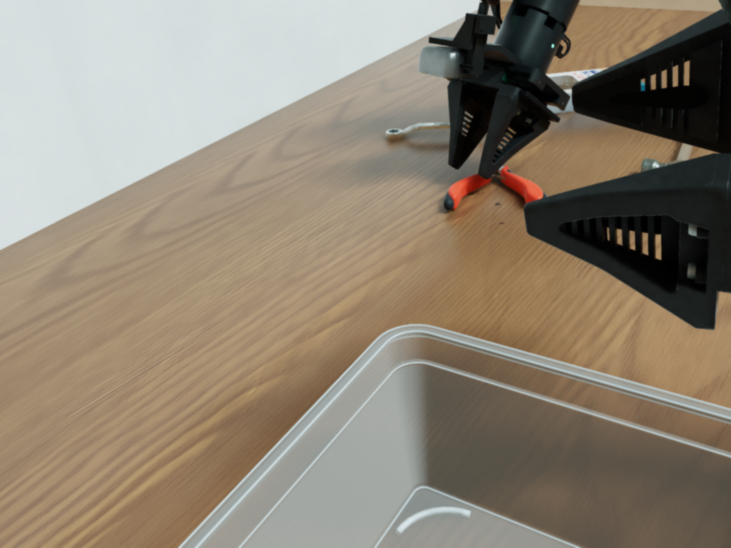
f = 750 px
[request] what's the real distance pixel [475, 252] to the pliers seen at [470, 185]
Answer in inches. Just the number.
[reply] 4.4
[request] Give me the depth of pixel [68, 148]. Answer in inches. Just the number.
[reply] 28.9
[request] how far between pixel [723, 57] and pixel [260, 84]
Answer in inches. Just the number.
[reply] 27.2
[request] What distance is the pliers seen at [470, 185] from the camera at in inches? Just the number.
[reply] 28.1
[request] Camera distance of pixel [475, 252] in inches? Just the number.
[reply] 24.5
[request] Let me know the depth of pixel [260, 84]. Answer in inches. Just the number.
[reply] 36.9
